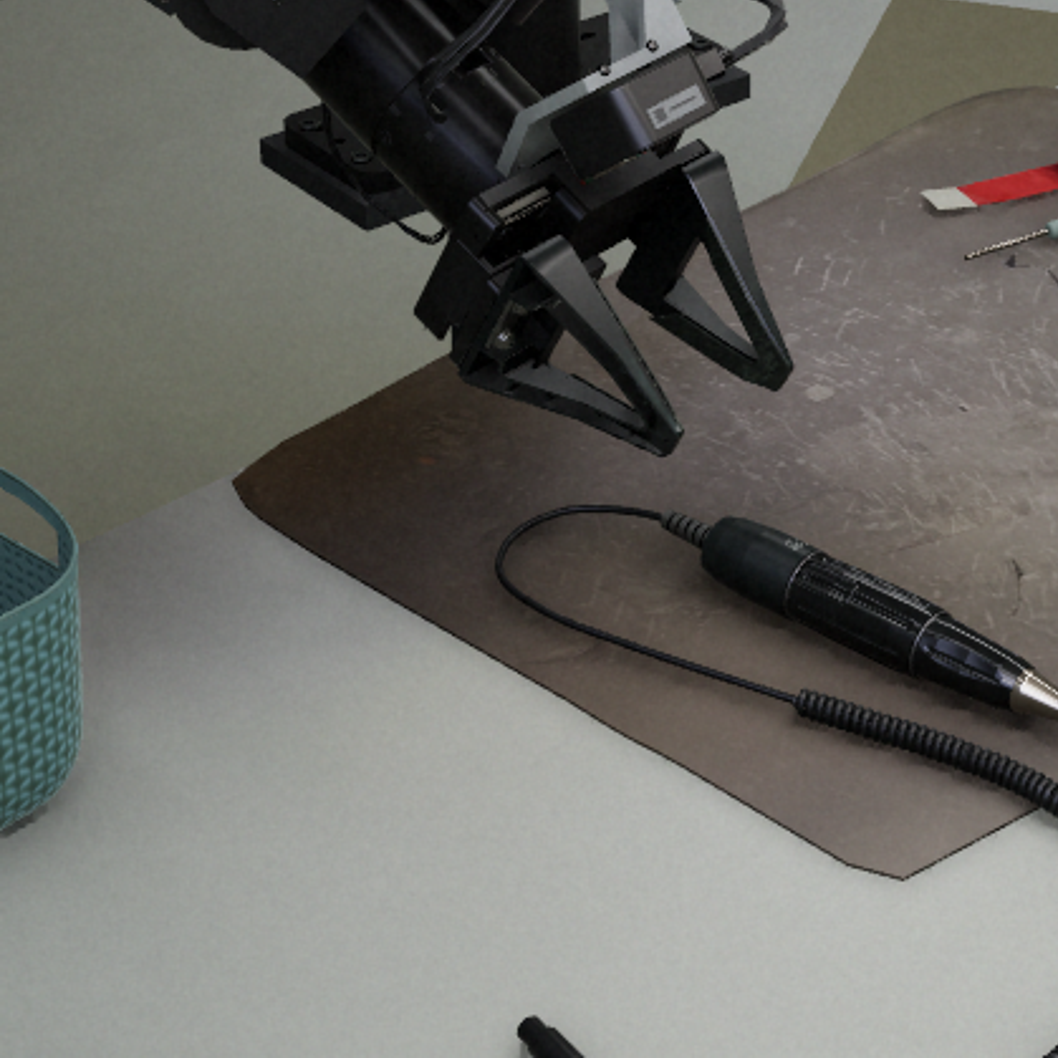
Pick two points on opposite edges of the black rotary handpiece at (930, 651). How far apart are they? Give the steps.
Physical size ~ 2.5 cm
Endpoints: (918, 678), (949, 613)
Apparent size = sqrt((949 - 918)**2 + (678 - 613)**2) = 72 px
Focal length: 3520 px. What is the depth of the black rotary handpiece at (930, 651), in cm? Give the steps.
Distance from the camera = focal length * physical size / apparent size = 3520 * 2.5 / 72 = 122.2 cm
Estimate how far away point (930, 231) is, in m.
1.49
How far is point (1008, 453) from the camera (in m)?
1.34
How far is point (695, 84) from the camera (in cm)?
117.0
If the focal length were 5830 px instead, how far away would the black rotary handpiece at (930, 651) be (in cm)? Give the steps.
Distance from the camera = focal length * physical size / apparent size = 5830 * 2.5 / 72 = 202.4 cm
